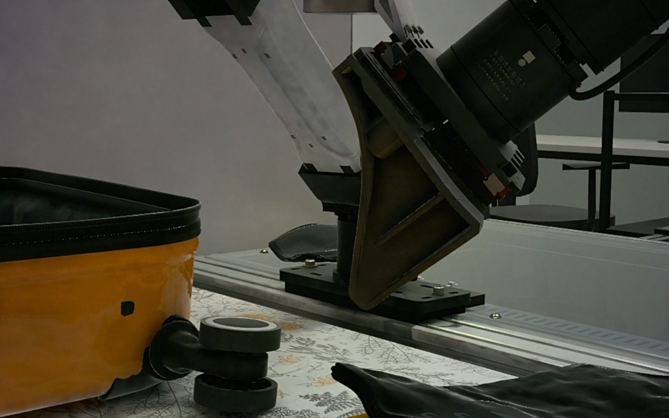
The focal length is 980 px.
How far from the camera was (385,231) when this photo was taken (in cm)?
48.2

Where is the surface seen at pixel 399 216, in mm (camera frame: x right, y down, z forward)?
(32, 4, 478)

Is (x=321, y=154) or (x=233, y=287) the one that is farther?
(x=233, y=287)

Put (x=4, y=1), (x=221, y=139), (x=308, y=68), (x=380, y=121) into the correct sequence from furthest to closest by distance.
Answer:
(x=221, y=139), (x=4, y=1), (x=308, y=68), (x=380, y=121)

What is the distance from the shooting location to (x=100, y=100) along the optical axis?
1079mm

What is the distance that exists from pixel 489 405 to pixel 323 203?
0.407 m

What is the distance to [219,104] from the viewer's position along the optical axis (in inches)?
46.51

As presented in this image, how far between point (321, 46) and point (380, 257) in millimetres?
828

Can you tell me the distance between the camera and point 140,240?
0.605 m

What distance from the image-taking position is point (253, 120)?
3.994 feet

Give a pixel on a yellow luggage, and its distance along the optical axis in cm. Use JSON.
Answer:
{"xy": [63, 336], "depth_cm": 58.6}

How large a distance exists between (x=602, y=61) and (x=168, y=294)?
31.3cm

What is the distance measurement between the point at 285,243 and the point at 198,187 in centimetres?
12.6

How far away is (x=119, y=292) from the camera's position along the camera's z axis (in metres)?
0.605

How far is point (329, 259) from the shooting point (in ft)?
3.448

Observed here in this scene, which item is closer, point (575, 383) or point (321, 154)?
point (575, 383)

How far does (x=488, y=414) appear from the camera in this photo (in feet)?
1.719

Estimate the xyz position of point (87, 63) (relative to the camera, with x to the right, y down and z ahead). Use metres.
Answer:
(-0.267, -0.157, 1.065)
